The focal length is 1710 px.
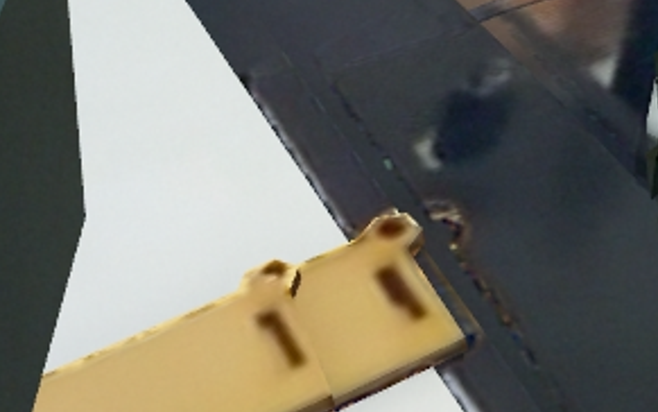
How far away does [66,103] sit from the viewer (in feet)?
0.308

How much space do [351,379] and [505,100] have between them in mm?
80

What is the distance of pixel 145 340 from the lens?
0.230 metres

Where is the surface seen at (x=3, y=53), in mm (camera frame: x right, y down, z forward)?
(-14, -7, 76)

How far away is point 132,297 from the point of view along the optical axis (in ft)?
0.802

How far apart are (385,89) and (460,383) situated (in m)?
0.083

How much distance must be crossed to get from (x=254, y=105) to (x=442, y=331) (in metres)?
0.065

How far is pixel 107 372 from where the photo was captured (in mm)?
226

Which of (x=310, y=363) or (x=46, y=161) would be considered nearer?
(x=46, y=161)

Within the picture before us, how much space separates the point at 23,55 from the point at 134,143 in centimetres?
19.1

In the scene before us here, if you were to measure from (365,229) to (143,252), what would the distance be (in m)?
0.034

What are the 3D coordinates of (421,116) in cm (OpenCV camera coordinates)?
(1.6, -1.5, 28.6)

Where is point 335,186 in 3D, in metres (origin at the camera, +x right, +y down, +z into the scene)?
(0.001, -0.003, 0.257)

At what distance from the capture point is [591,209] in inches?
10.28

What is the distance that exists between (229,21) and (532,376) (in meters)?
0.092

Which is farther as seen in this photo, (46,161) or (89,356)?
(89,356)

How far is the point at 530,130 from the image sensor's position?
27.8 cm

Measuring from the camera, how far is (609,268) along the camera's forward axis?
0.251 metres

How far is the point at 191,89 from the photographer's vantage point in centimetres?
28.0

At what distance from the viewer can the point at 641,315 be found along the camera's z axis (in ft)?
0.796
